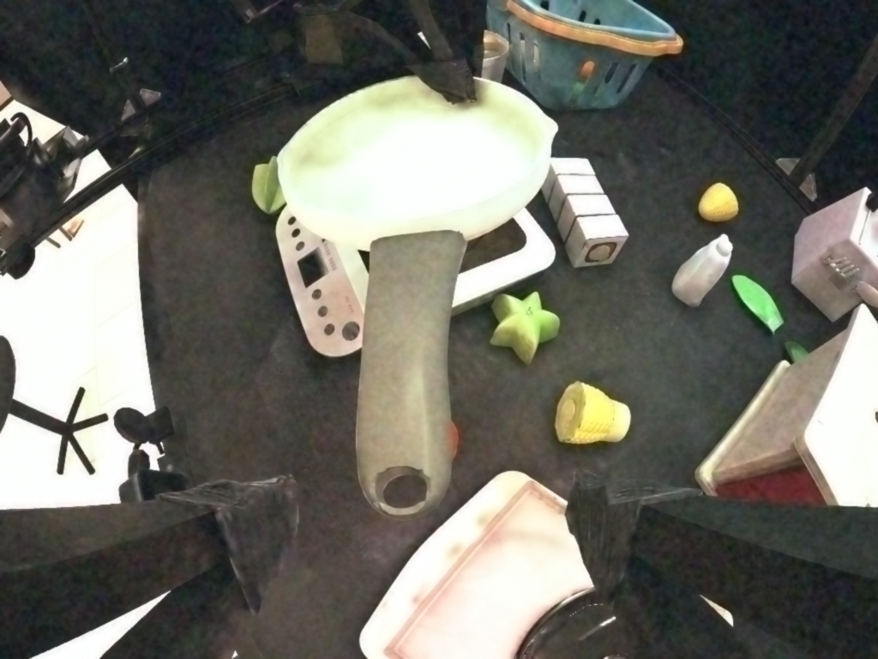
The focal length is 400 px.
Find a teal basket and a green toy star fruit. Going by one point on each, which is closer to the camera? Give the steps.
Teal basket: pixel (556, 33), depth ~ 28.0 cm
Green toy star fruit: pixel (515, 313), depth ~ 25.1 cm
Depths: 25.1 < 28.0
Answer: green toy star fruit
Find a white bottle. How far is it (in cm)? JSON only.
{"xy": [703, 277], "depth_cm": 25.4}
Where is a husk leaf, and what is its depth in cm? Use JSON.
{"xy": [749, 289], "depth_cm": 29.1}
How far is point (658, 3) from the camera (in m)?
0.397
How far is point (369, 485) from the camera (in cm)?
7.5
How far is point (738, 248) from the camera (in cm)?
31.8
